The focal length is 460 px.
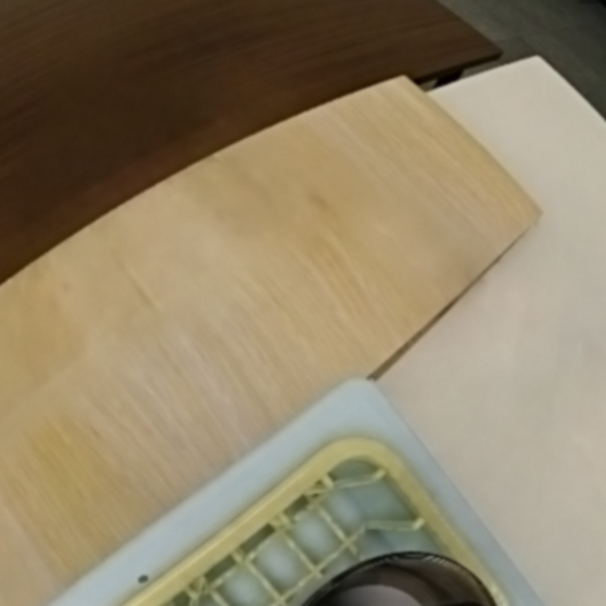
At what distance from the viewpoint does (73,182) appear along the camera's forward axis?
367mm

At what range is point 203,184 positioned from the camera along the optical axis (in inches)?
13.93

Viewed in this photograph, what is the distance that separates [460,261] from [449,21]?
1.656 feet

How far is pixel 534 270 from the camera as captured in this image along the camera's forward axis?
1.352 feet

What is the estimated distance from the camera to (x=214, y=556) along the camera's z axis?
0.17 metres

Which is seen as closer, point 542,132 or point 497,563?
point 497,563

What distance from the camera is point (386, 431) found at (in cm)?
21.0

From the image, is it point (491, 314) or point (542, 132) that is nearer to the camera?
point (491, 314)

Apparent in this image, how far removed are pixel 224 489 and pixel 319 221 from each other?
233mm

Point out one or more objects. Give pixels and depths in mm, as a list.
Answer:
- yellow dish rack (184, 573): 159 mm

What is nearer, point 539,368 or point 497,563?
point 497,563

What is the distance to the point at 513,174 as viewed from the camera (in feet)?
1.52

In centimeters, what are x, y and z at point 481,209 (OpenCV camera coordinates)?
(16.9, -9.2, 41.0)

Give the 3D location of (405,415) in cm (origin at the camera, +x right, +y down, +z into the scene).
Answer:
(7.7, 8.1, 32.3)

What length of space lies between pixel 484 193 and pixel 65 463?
16.78 inches

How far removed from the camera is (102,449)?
0.26 meters

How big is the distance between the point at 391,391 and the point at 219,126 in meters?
0.29

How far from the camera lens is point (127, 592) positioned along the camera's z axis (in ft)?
0.51
